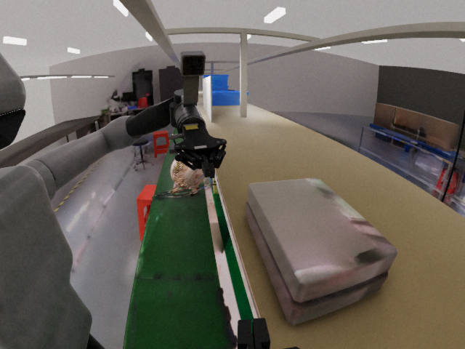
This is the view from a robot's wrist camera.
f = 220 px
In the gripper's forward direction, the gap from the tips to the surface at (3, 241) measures 4.4 cm.
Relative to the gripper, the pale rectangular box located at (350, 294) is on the right.
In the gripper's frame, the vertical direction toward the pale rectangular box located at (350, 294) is down.
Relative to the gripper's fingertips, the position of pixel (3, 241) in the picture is higher.
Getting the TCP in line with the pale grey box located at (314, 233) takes 7.3 cm to the right and 1.6 cm up.
